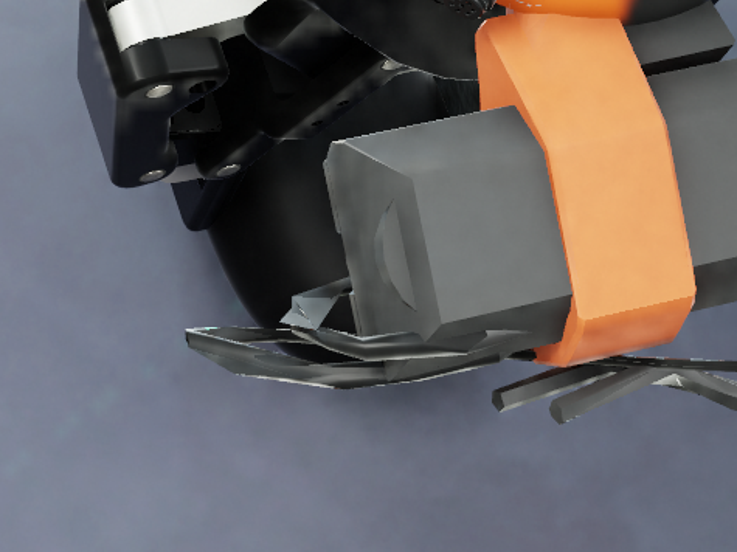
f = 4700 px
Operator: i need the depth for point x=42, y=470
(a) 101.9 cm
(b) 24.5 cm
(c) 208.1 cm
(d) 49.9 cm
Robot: (a) 101.9 cm
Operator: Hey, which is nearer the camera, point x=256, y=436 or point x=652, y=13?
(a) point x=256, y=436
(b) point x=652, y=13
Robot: (b) point x=652, y=13
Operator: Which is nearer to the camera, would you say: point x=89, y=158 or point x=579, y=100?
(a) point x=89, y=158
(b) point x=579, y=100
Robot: (b) point x=579, y=100
